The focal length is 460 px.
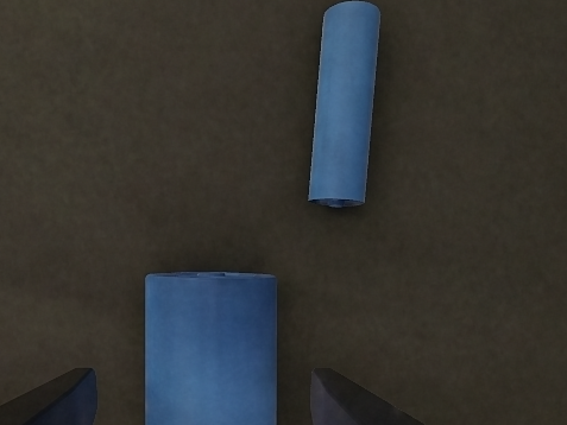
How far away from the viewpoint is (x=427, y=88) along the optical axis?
0.464ft

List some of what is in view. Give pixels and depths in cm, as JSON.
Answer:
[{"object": "thin blue rod", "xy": [346, 112], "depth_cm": 12.3}]

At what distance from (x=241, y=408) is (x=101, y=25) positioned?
0.360 feet

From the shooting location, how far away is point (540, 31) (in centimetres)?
14.7

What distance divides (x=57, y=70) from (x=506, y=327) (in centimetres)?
14.7

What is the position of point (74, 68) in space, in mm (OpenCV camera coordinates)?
(-60, -40, 129)

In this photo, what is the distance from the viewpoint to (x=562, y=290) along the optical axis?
0.465ft

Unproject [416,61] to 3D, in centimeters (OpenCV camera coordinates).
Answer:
(3.6, -4.1, 14.2)

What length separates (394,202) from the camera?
13.7 centimetres

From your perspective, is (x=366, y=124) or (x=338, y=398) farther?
(x=366, y=124)

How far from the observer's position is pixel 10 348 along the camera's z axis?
0.119m

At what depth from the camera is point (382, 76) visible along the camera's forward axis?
0.140m

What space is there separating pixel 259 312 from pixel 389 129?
68 millimetres

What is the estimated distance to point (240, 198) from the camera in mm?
132

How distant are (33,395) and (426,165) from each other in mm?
116

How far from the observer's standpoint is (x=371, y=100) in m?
0.127

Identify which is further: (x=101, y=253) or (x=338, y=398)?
(x=101, y=253)
